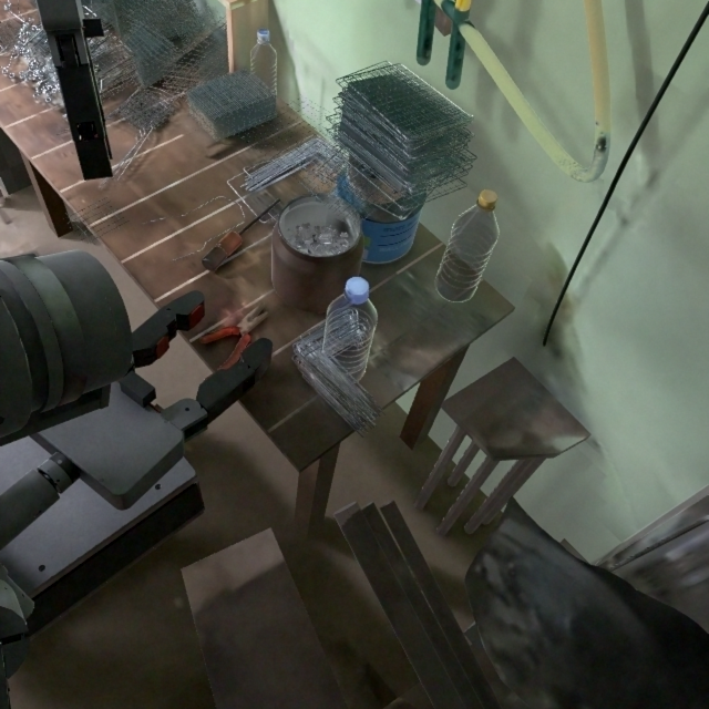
1. Give me the range from the camera to the red handled pliers at 242,327.
roughly 104.9 centimeters
2. Give me the range from the camera to the small clear bottle at 268,61.
roughly 124.4 centimeters
3. Give me the range from the camera to the small stool at 525,434.
roughly 114.5 centimeters
4. Give me the range from the camera to point 399,625.
roughly 108.3 centimeters
5. Give me the range from the camera to point 147,96.
roughly 130.2 centimeters
6. Give me the range from the camera to point 300,225.
roughly 110.2 centimeters
7. So how far away from us is point 48,11 in this picture?
roughly 83.7 centimeters
8. From the camera's viewpoint, is point 329,191 closer in than point 286,247? Return a boolean.
false
